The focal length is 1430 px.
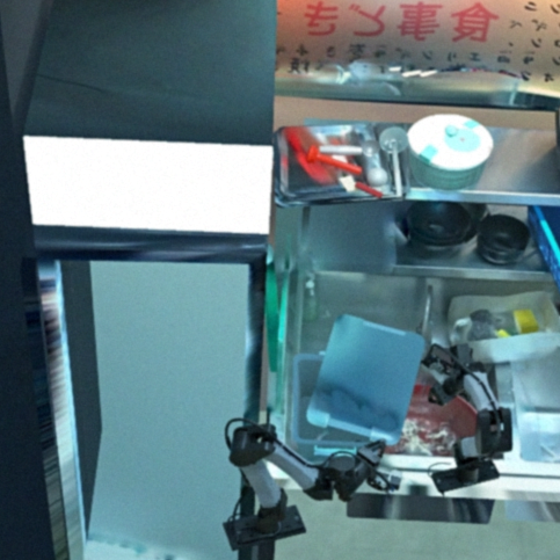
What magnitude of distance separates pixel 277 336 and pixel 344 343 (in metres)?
0.215

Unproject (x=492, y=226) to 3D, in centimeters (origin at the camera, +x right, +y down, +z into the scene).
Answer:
(64.5, -16.2, 436.2)

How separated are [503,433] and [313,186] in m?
0.862

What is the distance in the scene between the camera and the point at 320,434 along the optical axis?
434.8 centimetres

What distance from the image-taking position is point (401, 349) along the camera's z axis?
4198 millimetres

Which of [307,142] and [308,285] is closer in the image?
[307,142]

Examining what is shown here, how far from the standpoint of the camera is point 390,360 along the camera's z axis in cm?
417.5

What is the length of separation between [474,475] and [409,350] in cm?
42.0

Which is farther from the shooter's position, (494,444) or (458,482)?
(458,482)

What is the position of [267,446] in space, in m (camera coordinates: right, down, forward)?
(-0.034, 0.444, 3.809)

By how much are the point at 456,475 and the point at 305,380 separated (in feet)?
1.815

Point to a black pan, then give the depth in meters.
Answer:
(443, 223), 4.344 meters

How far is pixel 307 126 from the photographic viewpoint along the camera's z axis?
4.165m

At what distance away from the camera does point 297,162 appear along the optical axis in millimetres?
4088

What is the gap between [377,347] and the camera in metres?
4.197

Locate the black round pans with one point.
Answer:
[513,235]

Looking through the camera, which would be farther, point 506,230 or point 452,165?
point 506,230

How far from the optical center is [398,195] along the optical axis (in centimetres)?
395.1

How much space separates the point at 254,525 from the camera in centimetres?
410.1
